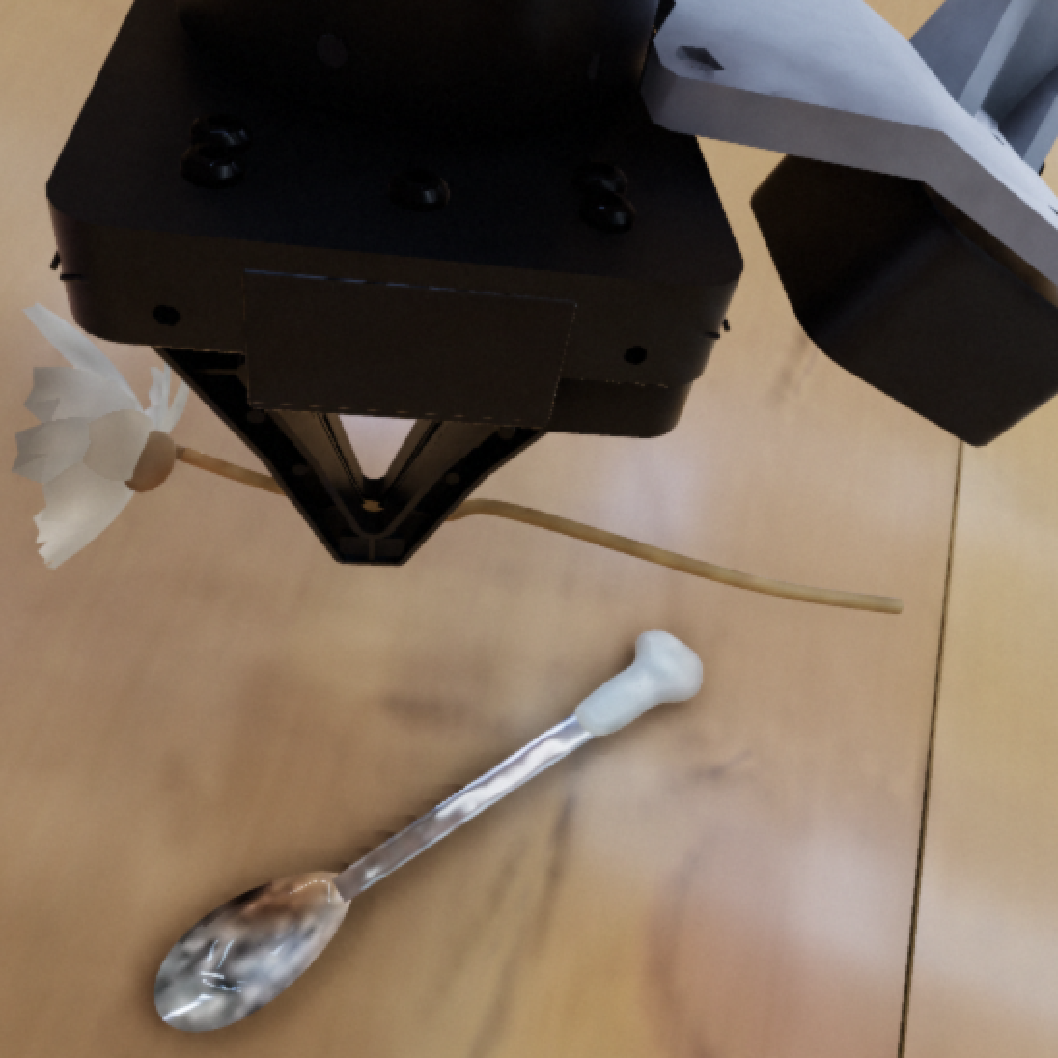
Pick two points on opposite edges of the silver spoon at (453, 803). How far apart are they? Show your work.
Actual span ~ 14.5 cm
Endpoints: (160, 1013), (681, 641)
Span in pixels = sqrt((681 - 160)**2 + (1013 - 641)**2) = 640 px
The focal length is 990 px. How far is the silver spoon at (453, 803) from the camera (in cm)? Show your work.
Distance = focal length * actual span / span in pixels = 990 * 14.5 / 640 = 22.4 cm
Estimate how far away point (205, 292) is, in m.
0.090
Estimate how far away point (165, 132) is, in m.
0.096
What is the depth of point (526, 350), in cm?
9.8
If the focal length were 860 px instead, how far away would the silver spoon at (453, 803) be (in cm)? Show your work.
Distance = focal length * actual span / span in pixels = 860 * 14.5 / 640 = 19.5 cm
